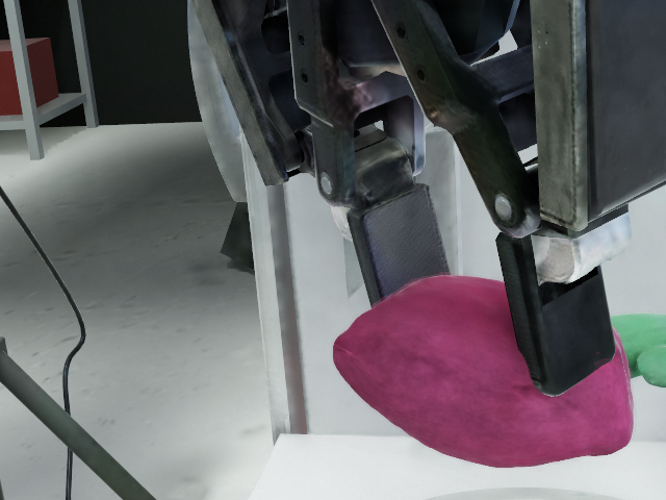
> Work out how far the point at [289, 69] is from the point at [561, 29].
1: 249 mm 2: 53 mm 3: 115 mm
3
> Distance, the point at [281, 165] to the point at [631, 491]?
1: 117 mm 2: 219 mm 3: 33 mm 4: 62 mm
2
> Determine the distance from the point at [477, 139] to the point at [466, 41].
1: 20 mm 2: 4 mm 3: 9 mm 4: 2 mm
1
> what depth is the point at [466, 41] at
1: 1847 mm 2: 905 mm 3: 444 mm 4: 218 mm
4
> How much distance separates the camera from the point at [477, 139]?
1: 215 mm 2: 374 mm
1
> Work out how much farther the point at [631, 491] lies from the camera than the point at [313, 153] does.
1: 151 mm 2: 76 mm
1
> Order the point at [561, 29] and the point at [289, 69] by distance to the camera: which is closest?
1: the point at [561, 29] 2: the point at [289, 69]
1
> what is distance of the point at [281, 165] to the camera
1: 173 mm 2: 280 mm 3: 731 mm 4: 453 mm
2
